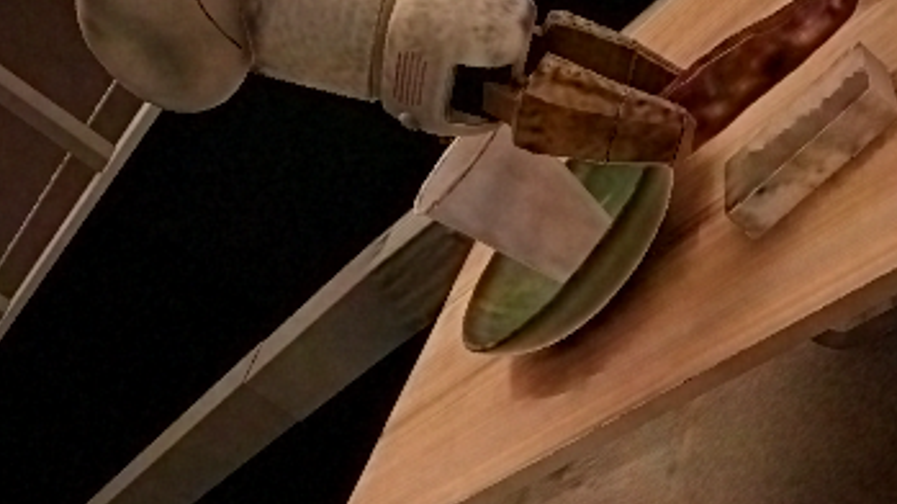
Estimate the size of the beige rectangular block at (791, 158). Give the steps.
Physical size ≈ 11.8 cm
Opposite edges: (727, 218), (888, 69)
Size in pixels = √((888 - 727)² + (218 - 69)²) = 219 px
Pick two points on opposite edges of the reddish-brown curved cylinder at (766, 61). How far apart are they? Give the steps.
Physical size ≈ 3.3 cm
Opposite edges: (740, 31), (781, 79)
Size in pixels = √((781 - 740)² + (79 - 31)²) = 63 px
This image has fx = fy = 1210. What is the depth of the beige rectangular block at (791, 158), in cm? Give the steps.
Depth = focal length · physical size / size in pixels = 1210 · 11.8 / 219 = 65.2 cm
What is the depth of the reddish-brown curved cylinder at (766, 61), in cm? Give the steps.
Depth = focal length · physical size / size in pixels = 1210 · 3.3 / 63 = 63.4 cm
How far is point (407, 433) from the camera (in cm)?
99.1
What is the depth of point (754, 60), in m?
0.62
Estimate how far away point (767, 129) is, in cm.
69.7
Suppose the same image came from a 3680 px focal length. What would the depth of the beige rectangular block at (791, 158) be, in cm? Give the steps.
Depth = focal length · physical size / size in pixels = 3680 · 11.8 / 219 = 198.3 cm
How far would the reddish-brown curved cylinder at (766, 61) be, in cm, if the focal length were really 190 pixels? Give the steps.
Depth = focal length · physical size / size in pixels = 190 · 3.3 / 63 = 10.0 cm
